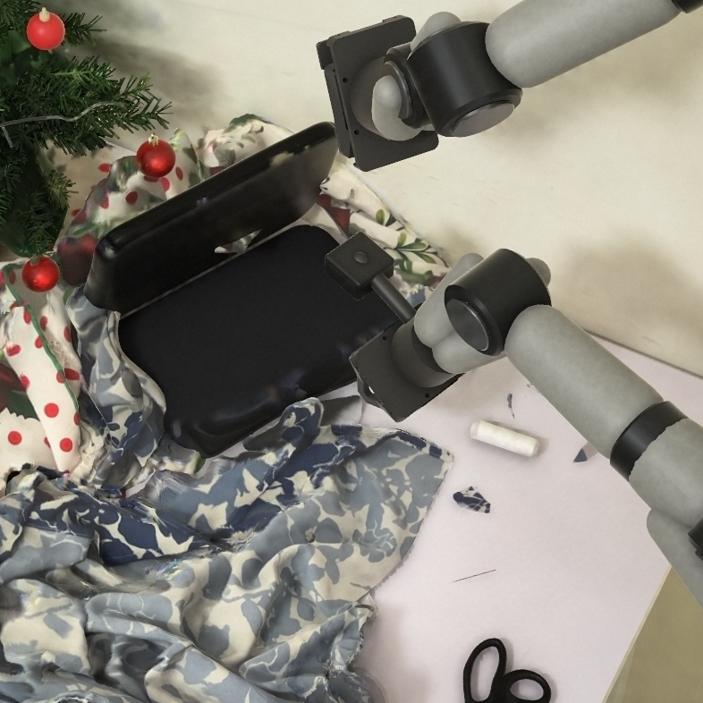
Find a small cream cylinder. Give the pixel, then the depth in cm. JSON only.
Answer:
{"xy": [478, 426], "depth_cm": 218.9}

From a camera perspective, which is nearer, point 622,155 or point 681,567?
point 681,567

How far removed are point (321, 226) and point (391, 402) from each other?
30.4 centimetres

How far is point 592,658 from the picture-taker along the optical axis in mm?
2079

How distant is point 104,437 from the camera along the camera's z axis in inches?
84.93

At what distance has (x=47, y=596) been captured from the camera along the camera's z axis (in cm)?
202.4

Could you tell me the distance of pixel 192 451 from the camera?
2.165 metres

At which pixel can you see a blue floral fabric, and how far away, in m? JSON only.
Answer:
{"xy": [150, 687], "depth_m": 2.009}

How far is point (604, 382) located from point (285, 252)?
18.77 inches

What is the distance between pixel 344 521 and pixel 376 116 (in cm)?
42.6

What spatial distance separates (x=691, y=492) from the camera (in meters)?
1.847

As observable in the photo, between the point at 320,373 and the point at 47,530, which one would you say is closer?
the point at 47,530

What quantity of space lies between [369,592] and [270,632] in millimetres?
92

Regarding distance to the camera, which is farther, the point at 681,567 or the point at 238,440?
the point at 238,440

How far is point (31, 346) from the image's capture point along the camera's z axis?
7.063 feet

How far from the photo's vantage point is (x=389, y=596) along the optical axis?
210.6 centimetres

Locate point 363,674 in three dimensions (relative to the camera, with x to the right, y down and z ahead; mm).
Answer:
(9, 248, 2011)

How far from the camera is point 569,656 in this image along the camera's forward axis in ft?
6.820

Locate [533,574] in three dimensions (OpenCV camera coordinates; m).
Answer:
(0.147, 0.181, 2.123)
